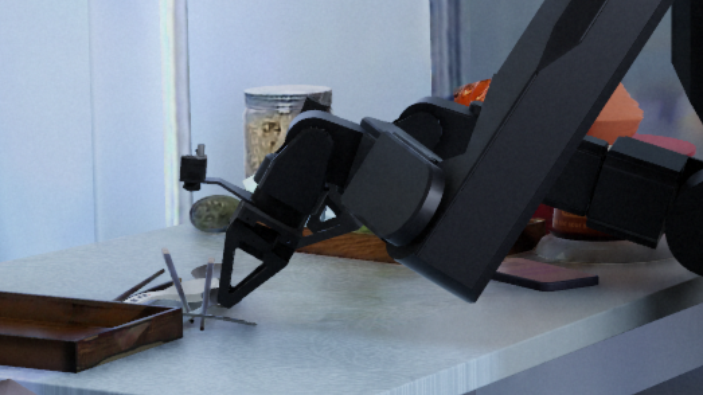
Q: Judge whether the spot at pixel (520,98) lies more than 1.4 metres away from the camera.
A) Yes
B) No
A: A
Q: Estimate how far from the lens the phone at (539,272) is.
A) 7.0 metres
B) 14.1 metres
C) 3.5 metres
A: C
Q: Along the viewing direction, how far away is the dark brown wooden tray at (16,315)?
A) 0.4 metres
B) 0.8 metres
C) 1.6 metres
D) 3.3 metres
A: D
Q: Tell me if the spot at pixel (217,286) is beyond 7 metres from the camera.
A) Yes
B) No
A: B
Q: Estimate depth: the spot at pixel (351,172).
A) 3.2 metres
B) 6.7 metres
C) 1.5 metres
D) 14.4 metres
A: A
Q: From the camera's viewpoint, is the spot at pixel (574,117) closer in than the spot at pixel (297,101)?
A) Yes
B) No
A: A
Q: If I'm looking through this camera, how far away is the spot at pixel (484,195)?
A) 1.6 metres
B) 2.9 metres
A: B
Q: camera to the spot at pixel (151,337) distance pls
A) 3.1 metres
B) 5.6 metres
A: A
